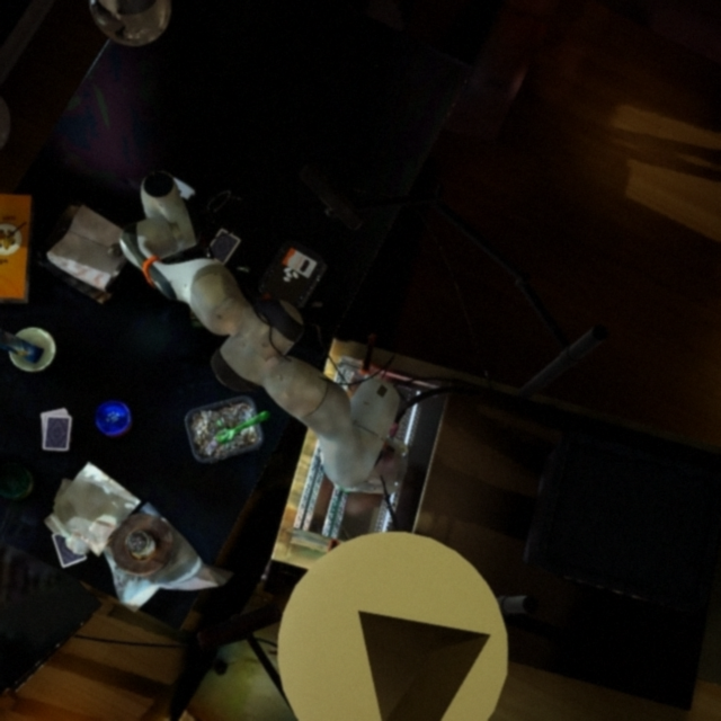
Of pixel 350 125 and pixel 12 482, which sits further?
pixel 350 125

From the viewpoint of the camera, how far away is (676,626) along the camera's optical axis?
8.748 ft

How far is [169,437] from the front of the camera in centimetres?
272.3

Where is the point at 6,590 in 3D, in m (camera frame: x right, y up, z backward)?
(-0.973, -0.632, -2.870)

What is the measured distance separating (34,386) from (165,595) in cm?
63.8

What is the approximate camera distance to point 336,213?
7.341ft

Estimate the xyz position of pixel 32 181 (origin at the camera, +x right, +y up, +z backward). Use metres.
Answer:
(-0.895, 0.486, -2.848)

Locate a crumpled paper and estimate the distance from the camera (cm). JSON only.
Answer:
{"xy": [104, 516], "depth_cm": 264.6}

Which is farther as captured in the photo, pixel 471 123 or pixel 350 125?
pixel 471 123

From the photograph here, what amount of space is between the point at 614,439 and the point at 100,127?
1642 millimetres

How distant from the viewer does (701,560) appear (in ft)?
8.146

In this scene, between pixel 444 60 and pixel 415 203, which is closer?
pixel 415 203

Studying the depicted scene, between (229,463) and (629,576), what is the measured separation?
40.81 inches

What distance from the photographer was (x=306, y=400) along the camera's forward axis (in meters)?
2.151

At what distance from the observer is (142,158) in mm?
2897

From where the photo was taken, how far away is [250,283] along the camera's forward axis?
2.844m

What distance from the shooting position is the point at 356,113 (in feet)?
9.825

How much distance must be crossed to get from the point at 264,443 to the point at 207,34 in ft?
3.932
